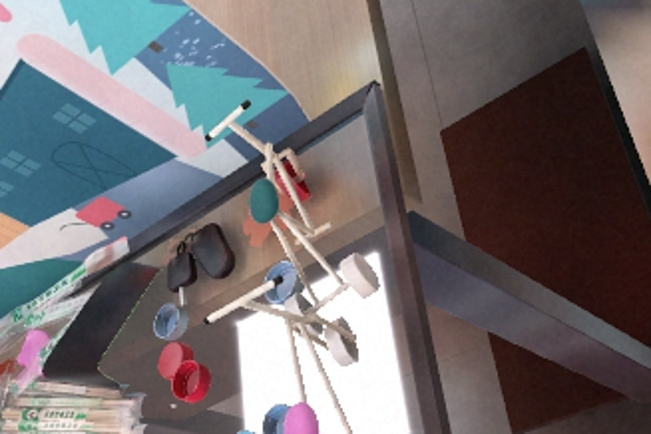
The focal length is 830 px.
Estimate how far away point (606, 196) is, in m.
1.318
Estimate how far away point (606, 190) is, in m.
1.321
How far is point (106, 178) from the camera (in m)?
0.718
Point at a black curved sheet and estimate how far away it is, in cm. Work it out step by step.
Pixel: (96, 331)
Edge pixels: (79, 384), (119, 264)
Apparent span = sqrt((119 - 79)^2 + (384 - 264)^2) = 126 px
Actual span: about 11.8 cm
Distance = focal length * actual span / apparent span = 830 * 11.8 / 126 = 77.7 cm
